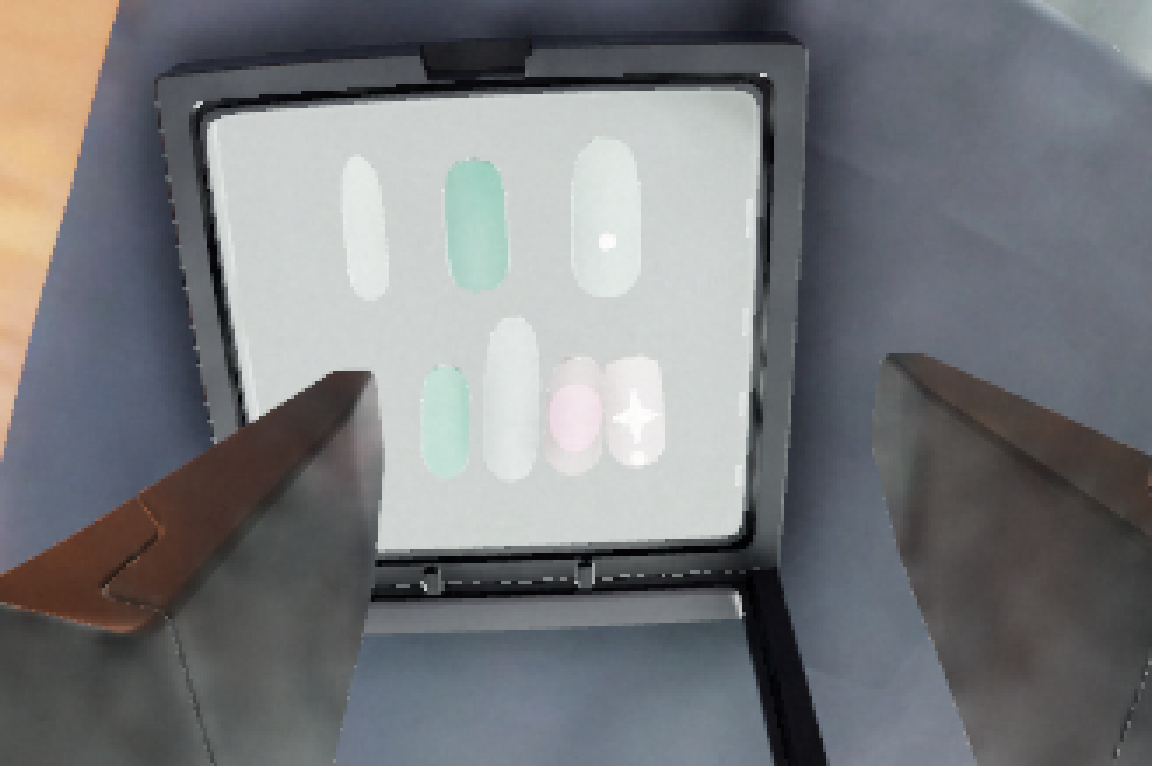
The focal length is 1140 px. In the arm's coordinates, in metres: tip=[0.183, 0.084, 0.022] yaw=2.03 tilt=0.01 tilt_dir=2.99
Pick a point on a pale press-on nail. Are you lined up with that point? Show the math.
Pale press-on nail: at (600, 264)
Where the gripper would land: (598, 232)
Offset right in the image ≈ 0.000 m
Offset up in the image ≈ -0.006 m
Image right, in the arm's axes = (cos(yaw), sin(yaw)) = (cos(2.03), sin(2.03)) = (-0.443, 0.896)
Image up, in the arm's axes = (-sin(yaw), cos(yaw)) = (-0.896, -0.443)
Move = offset right × image right + offset up × image up = 0.000 × (-0.443, 0.896) + (-0.006) × (-0.896, -0.443) = (0.005, 0.003) m
New position = tip + move = (0.183, 0.084) + (0.005, 0.003) = (0.188, 0.087) m
Length of the move = √(0.005² + 0.003²) = 0.006 m
Lined up (within 0.02 m)? 0.006 < 0.02, so yes
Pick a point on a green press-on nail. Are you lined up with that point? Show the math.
Green press-on nail: at (481, 197)
Where the gripper would land: (598, 232)
Offset right in the image ≈ -0.016 m
Offset up in the image ≈ 0.006 m
Image right, in the arm's axes = (cos(yaw), sin(yaw)) = (cos(2.03), sin(2.03)) = (-0.443, 0.896)
Image up, in the arm's axes = (-sin(yaw), cos(yaw)) = (-0.896, -0.443)
Move = offset right × image right + offset up × image up = -0.016 × (-0.443, 0.896) + 0.006 × (-0.896, -0.443) = (0.002, -0.017) m
New position = tip + move = (0.183, 0.084) + (0.002, -0.017) = (0.185, 0.067) m
Length of the move = √(0.002² + (-0.017)²) = 0.017 m
Lined up (within 0.02 m)? 0.017 < 0.02, so yes
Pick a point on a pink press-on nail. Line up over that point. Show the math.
Pink press-on nail: at (579, 400)
Where the gripper would land: (598, 232)
Offset right in the image ≈ -0.003 m
Offset up in the image ≈ -0.027 m
Image right, in the arm's axes = (cos(yaw), sin(yaw)) = (cos(2.03), sin(2.03)) = (-0.443, 0.896)
Image up, in the arm's axes = (-sin(yaw), cos(yaw)) = (-0.896, -0.443)
Move = offset right × image right + offset up × image up = -0.003 × (-0.443, 0.896) + (-0.027) × (-0.896, -0.443) = (0.026, 0.009) m
New position = tip + move = (0.183, 0.084) + (0.026, 0.009) = (0.209, 0.093) m
Length of the move = √(0.026² + 0.009²) = 0.028 m
Already lined up (within 0.02 m)? 0.028 ≥ 0.02, so no
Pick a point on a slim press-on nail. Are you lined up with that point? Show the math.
Slim press-on nail: at (358, 225)
Where the gripper would land: (598, 232)
Offset right in the image ≈ -0.034 m
Offset up in the image ≈ 0.002 m
Image right, in the arm's axes = (cos(yaw), sin(yaw)) = (cos(2.03), sin(2.03)) = (-0.443, 0.896)
Image up, in the arm's axes = (-sin(yaw), cos(yaw)) = (-0.896, -0.443)
Move = offset right × image right + offset up × image up = -0.034 × (-0.443, 0.896) + 0.002 × (-0.896, -0.443) = (0.013, -0.031) m
New position = tip + move = (0.183, 0.084) + (0.013, -0.031) = (0.196, 0.053) m
Length of the move = √(0.013² + (-0.031)²) = 0.034 m
Lined up (within 0.02 m)? 0.034 ≥ 0.02, so no
